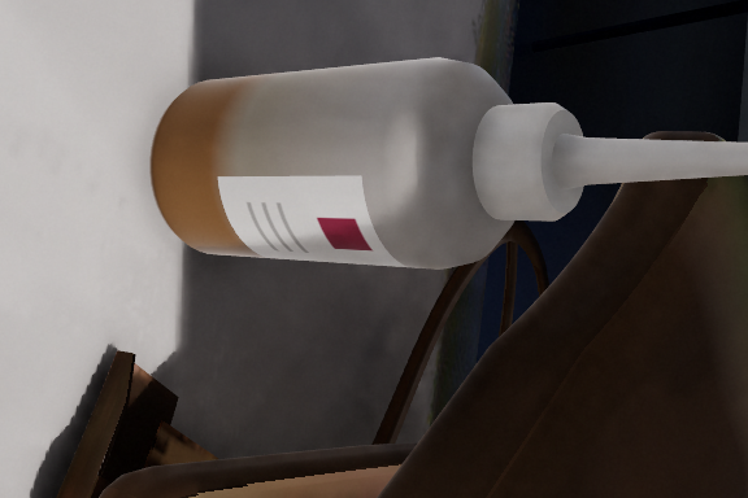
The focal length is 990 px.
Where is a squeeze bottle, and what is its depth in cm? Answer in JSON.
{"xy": [298, 138], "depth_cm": 26.0}
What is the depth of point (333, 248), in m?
0.265
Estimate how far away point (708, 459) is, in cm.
32.1
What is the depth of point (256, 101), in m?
0.277
